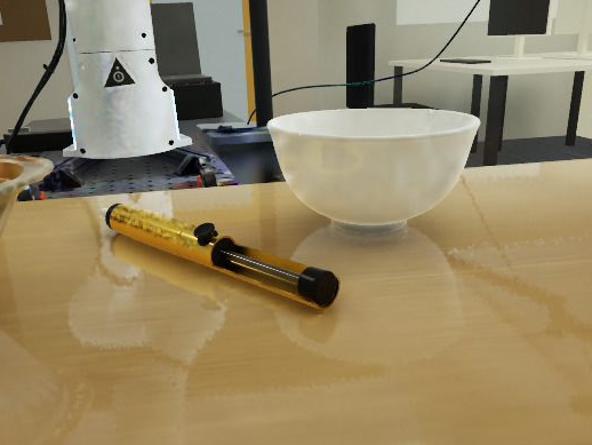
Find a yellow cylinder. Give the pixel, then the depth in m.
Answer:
[284,275], 0.246 m

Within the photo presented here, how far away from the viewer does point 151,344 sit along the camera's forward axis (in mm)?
211

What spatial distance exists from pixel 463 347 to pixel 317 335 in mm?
56

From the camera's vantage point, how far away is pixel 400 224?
330mm

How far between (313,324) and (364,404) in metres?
0.054

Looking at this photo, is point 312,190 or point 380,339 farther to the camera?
point 312,190

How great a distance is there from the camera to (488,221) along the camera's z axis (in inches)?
13.40

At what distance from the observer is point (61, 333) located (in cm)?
22.0

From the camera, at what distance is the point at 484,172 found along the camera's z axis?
0.460 metres

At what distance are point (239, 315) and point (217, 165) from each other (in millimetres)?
581

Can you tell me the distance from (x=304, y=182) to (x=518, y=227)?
137 millimetres

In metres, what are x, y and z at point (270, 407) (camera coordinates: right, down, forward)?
(-0.009, 0.061, 0.173)

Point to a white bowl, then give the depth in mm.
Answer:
(327, 156), 279 mm

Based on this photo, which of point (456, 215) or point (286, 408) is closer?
point (286, 408)

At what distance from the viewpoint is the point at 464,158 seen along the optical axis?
0.300 metres

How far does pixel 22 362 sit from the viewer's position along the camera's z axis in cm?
20.1

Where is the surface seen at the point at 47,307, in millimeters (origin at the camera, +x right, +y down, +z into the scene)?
(-117, 40, 243)

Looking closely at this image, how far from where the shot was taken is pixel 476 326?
21.9cm

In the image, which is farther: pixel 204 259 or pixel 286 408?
pixel 204 259
